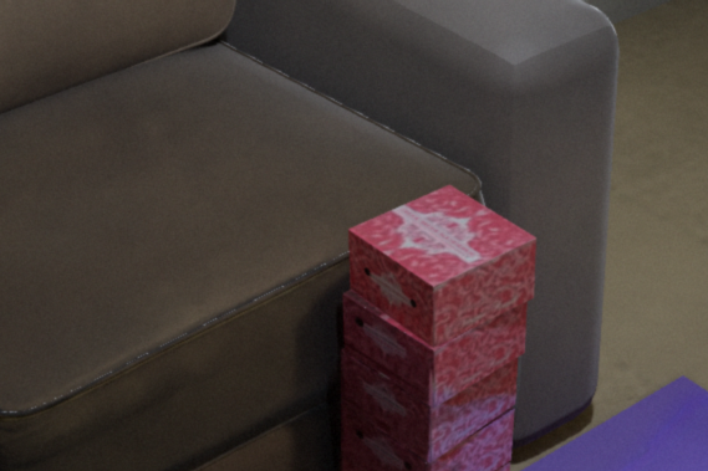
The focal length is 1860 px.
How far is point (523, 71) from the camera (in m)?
2.134
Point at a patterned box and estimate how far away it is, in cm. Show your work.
Position in the image: (478, 276)
Endpoints: (367, 300), (517, 226)
Apparent size = √((517 − 367)² + (300 − 226)²) = 167 px
True size ≈ 17.8 cm
Depth = focal length × true size ÷ apparent size = 1860 × 17.8 ÷ 167 = 198.3 cm
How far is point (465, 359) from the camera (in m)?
1.965
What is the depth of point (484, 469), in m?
2.115
